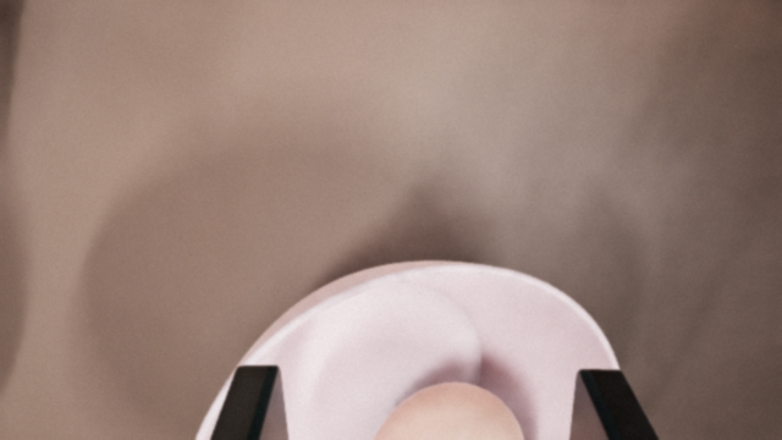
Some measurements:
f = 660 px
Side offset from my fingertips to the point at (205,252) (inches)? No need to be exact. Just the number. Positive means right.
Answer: -2
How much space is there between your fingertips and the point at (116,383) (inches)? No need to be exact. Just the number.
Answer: 5
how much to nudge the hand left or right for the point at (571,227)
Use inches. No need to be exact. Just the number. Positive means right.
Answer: +2
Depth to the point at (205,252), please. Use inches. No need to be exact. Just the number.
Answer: 7
